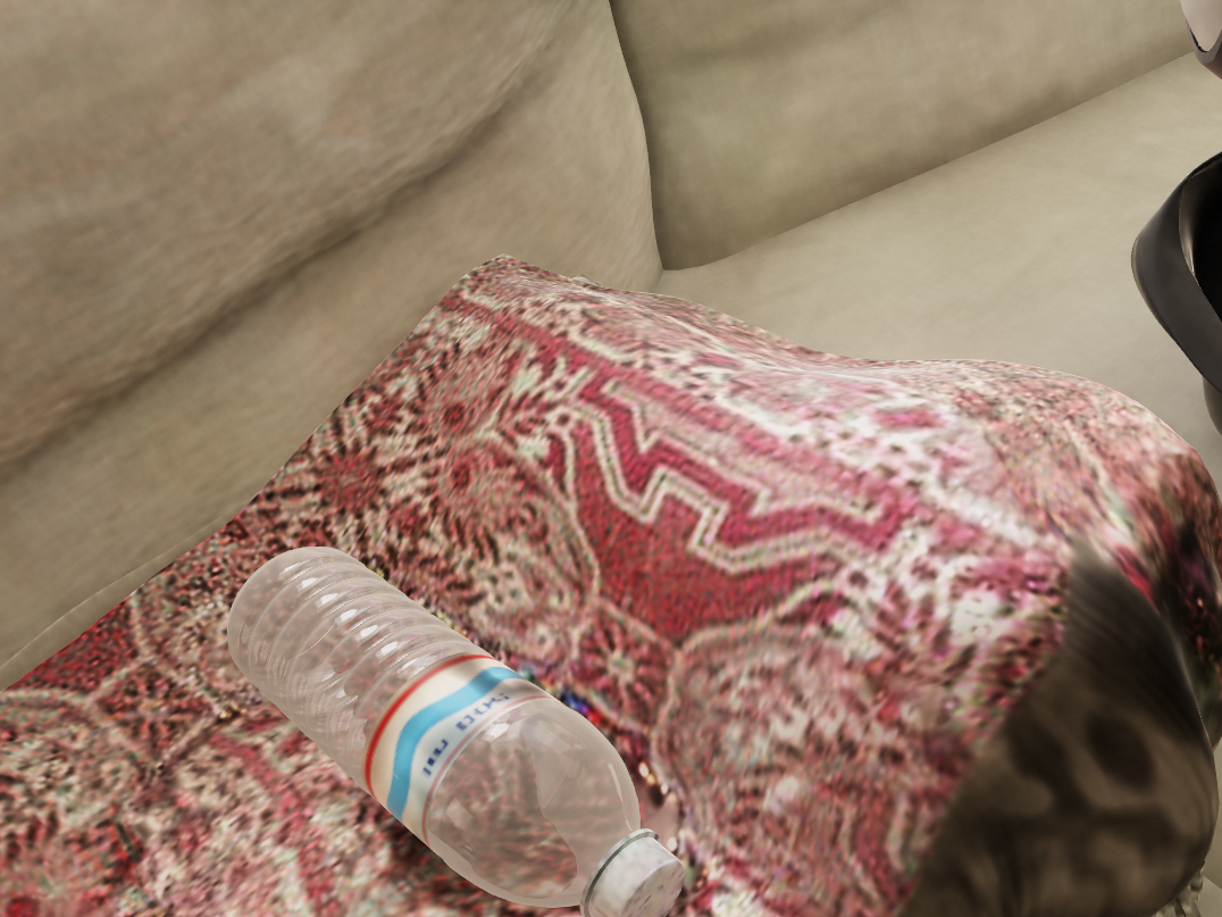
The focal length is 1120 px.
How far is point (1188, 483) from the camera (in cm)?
31.0
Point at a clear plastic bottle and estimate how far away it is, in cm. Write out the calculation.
Location: (488, 809)
Endpoints: (370, 795), (486, 651)
Size in pixels = sqrt((486 - 370)^2 + (795 - 651)^2) = 185 px
Real size ≈ 5.9 cm
Distance = focal length * real size / size in pixels = 1120 * 5.9 / 185 = 35.7 cm
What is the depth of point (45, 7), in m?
0.41
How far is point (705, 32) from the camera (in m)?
0.64
